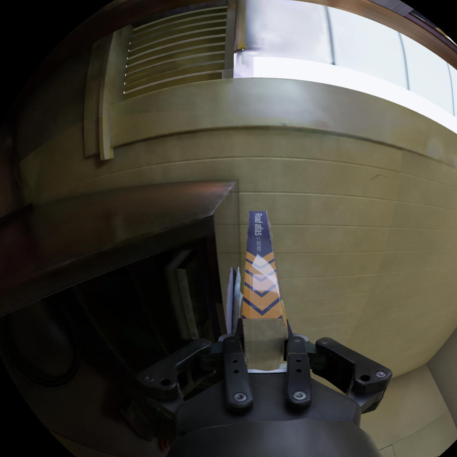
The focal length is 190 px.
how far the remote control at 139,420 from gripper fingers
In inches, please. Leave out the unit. 17.7
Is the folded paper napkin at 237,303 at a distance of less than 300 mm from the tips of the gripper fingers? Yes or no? Yes.
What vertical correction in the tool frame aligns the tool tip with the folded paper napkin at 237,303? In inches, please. 1.2 down
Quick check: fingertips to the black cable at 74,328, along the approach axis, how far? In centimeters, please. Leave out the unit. 2.2
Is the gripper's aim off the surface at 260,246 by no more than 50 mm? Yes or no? No.
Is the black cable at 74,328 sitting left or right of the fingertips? left
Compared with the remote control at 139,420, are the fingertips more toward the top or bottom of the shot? Top.
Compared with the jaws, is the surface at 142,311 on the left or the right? left
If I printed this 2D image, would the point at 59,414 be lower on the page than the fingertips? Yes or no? Yes.
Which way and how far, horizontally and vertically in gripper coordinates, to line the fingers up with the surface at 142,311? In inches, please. 10.7 left and 3.5 down
